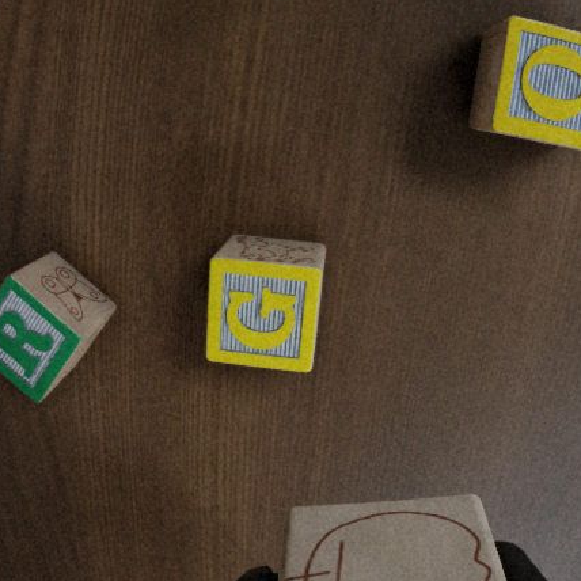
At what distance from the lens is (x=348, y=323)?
0.622 ft

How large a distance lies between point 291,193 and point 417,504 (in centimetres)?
11.5

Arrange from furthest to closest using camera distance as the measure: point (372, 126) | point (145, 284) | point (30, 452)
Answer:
point (30, 452)
point (145, 284)
point (372, 126)

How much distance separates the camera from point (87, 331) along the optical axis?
17.1cm

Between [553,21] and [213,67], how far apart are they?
0.332 ft

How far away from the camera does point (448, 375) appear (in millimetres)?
191

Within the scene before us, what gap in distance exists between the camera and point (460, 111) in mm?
167

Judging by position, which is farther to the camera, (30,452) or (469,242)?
(30,452)

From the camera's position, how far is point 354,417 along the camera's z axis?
7.83 inches

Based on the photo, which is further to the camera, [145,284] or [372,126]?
[145,284]

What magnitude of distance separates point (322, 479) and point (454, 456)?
4.7 cm

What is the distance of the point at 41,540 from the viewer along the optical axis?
0.23 meters

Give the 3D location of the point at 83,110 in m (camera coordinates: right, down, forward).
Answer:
(-0.065, -0.056, 0.177)

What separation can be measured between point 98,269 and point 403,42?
4.63 inches

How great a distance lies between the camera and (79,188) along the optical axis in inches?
7.26

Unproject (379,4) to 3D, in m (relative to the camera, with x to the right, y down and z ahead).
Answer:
(0.024, -0.083, 0.161)

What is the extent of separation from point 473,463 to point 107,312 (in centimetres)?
13.4

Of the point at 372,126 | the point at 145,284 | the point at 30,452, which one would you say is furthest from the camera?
the point at 30,452

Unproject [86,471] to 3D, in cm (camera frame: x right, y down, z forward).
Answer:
(-7.9, 6.7, 21.6)

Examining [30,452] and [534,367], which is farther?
[30,452]

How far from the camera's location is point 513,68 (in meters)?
0.14

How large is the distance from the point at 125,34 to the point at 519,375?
0.17 metres

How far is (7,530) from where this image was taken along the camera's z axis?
0.23 metres
